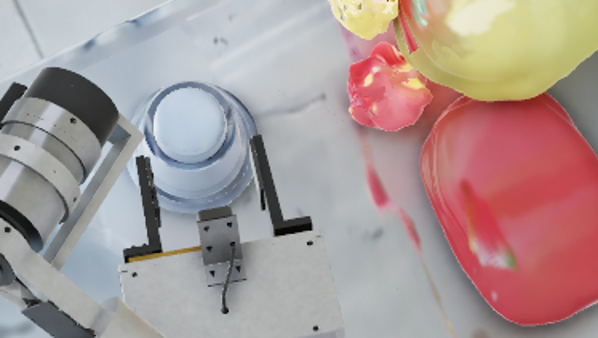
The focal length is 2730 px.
**Question:** Camera-to-pixel (566, 205) range?
**Answer:** 6.8 ft.

**Question:** Camera distance of pixel (178, 100)?
**Answer:** 6.6 ft.

**Question:** What's the 3D distance pixel (355, 40) to pixel (475, 308)?
**Answer:** 0.7 ft.

